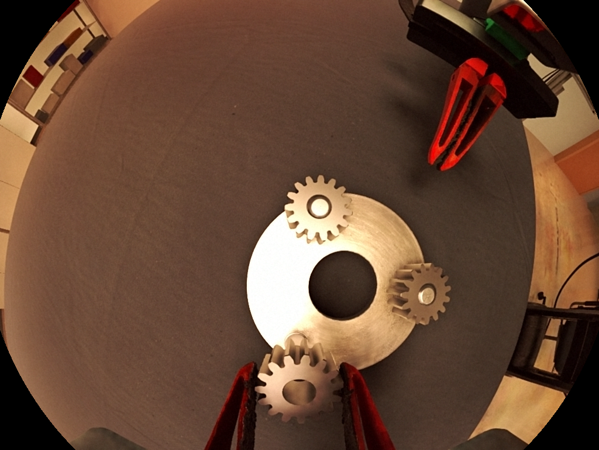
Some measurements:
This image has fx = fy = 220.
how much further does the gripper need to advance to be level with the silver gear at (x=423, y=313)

0.025 meters

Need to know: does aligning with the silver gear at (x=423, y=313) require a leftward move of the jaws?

nope

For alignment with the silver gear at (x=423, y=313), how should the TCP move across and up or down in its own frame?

right: 0.082 meters, up: 0.014 meters

